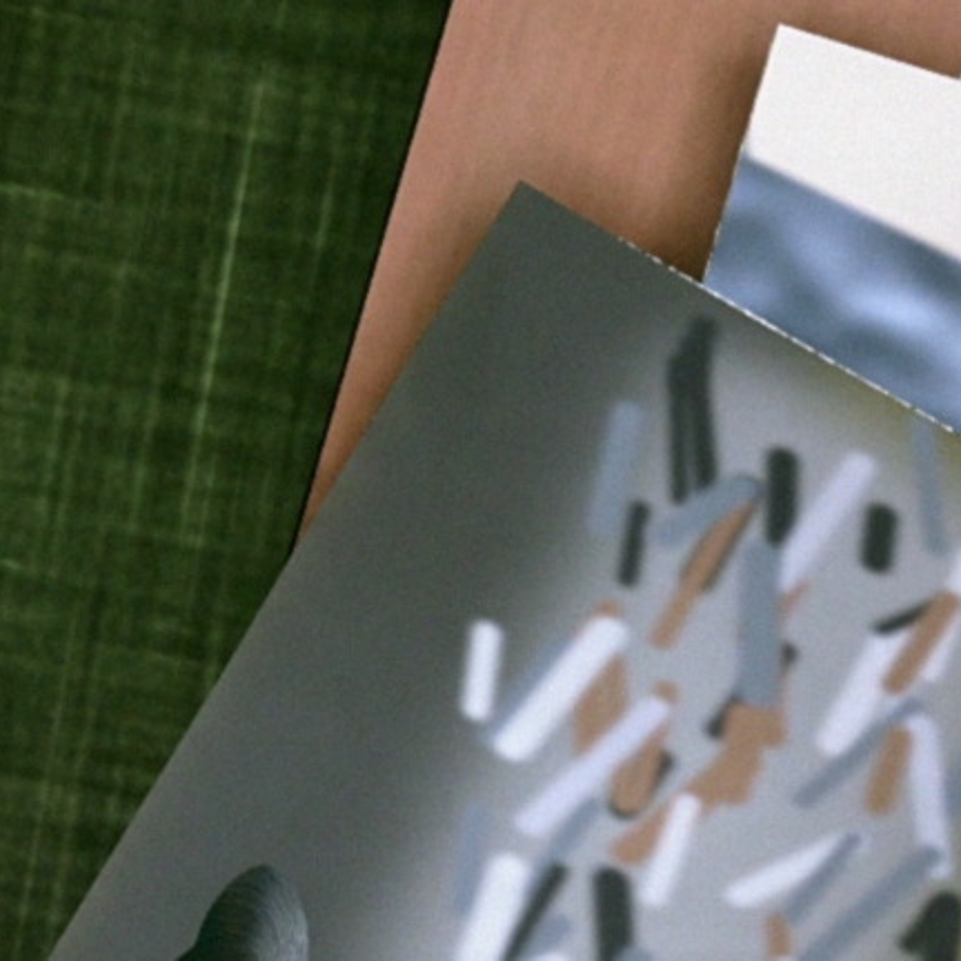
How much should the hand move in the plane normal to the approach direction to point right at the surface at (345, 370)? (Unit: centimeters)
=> 4.7 cm to the left; 4.9 cm up
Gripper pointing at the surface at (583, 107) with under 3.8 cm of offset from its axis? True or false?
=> False
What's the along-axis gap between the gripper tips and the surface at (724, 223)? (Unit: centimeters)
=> 8.9 cm
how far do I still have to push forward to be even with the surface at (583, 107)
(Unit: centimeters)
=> 10.2 cm
